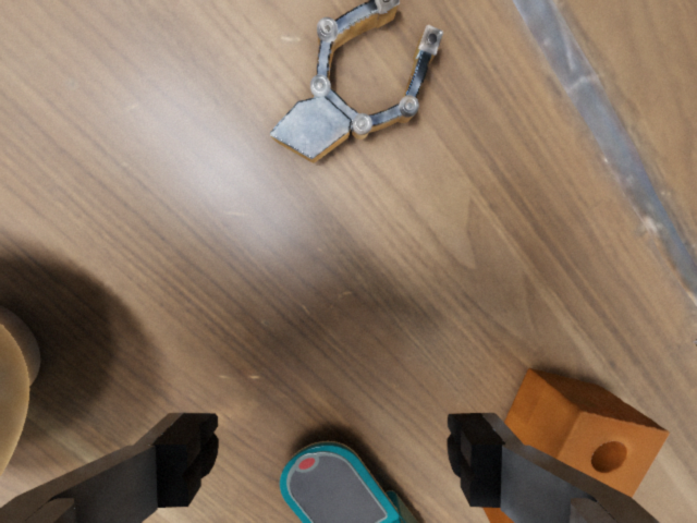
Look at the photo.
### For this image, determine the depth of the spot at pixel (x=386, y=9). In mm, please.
approximately 119 millimeters

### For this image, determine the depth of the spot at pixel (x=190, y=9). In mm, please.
approximately 125 millimeters

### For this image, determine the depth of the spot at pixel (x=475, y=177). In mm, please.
approximately 148 millimeters

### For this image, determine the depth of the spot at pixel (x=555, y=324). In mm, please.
approximately 169 millimeters

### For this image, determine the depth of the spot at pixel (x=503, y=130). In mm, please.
approximately 144 millimeters

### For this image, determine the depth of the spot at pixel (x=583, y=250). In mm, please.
approximately 160 millimeters

